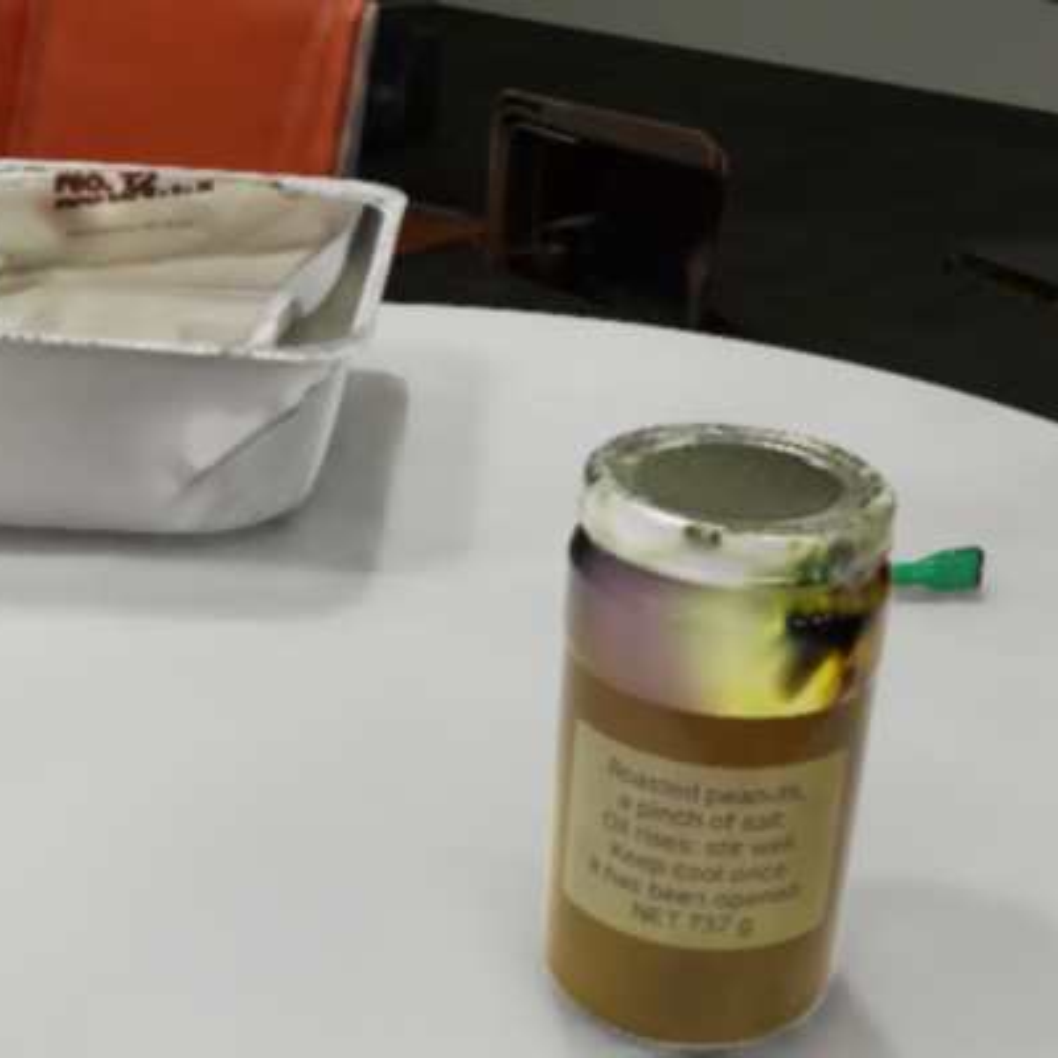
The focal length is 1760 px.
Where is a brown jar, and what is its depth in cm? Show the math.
Location: (694, 913)
Edges: (553, 777), (859, 811)
Apparent size = √((859 − 553)² + (811 − 777)²) = 308 px
Physical size ≈ 8.5 cm
Distance = focal length × physical size / apparent size = 1760 × 8.5 / 308 = 48.6 cm
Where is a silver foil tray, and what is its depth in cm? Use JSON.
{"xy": [244, 440], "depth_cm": 75.3}
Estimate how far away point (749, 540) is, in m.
0.43
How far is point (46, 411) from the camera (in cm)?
73.1
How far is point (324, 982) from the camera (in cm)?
50.4
